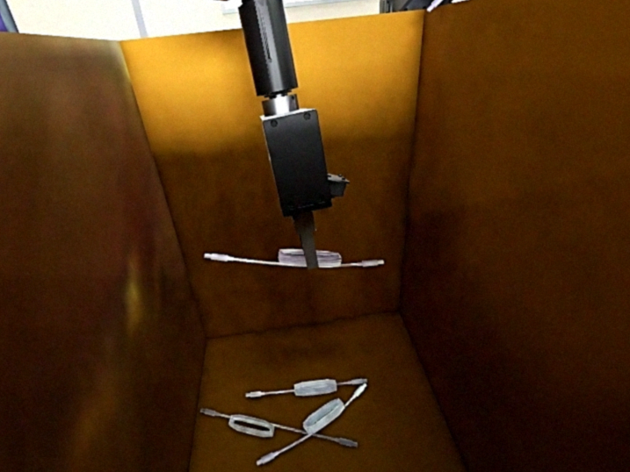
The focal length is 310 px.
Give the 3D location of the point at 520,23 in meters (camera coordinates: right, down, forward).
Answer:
(0.168, -0.180, 0.269)

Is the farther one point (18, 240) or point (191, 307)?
point (191, 307)

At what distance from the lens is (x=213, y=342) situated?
0.668m

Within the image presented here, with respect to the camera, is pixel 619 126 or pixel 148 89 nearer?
pixel 619 126

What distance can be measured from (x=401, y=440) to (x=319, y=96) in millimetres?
530

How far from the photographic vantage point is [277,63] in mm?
267

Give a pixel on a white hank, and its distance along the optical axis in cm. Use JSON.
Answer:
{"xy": [248, 431], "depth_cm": 51.4}

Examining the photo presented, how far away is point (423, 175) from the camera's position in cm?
50.9

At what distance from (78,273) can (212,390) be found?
0.416 m

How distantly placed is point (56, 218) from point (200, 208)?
292 millimetres

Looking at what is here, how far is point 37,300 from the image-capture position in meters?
0.198

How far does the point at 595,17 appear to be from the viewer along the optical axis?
0.210 meters

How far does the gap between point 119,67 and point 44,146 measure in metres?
0.209

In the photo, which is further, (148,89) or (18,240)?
(148,89)

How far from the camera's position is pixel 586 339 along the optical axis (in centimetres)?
26.1

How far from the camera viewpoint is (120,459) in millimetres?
292

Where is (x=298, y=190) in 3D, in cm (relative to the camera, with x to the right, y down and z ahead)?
(-1.7, -4.0, 26.1)

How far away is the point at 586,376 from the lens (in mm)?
267
